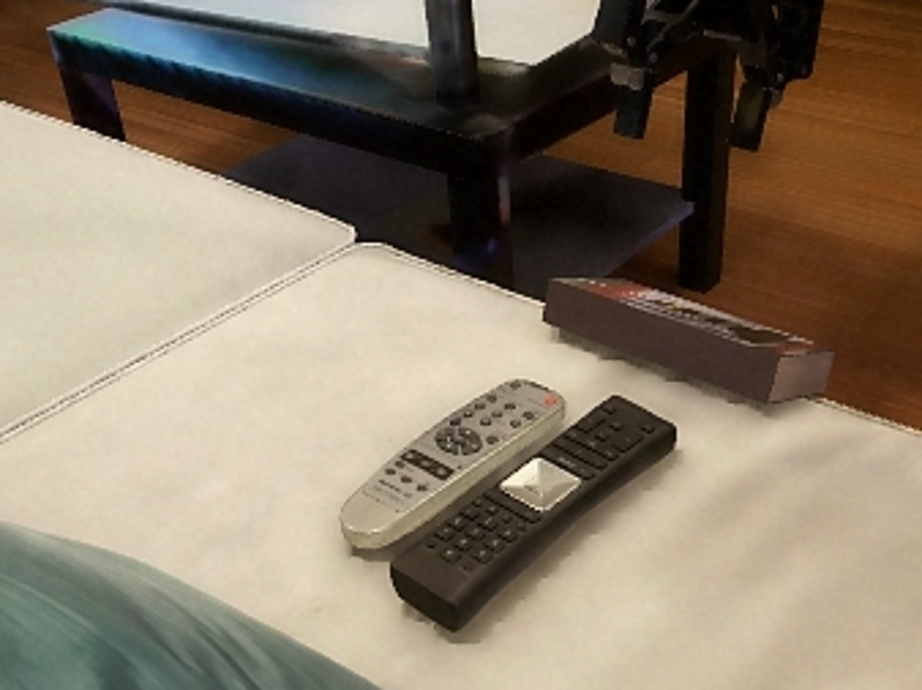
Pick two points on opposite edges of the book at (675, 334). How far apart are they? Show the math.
True size ≈ 19.5 cm
Endpoints: (545, 291), (826, 385)
Size in the image = √((826 - 545)² + (385 - 291)²) = 296 px
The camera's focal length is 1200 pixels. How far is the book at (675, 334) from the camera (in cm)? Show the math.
Depth = focal length × true size / size in the image = 1200 × 19.5 / 296 = 79.1 cm
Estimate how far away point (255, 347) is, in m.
0.841
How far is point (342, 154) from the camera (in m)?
2.018
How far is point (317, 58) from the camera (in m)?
1.532
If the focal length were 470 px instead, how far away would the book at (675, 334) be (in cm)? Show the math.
Depth = focal length × true size / size in the image = 470 × 19.5 / 296 = 31.0 cm
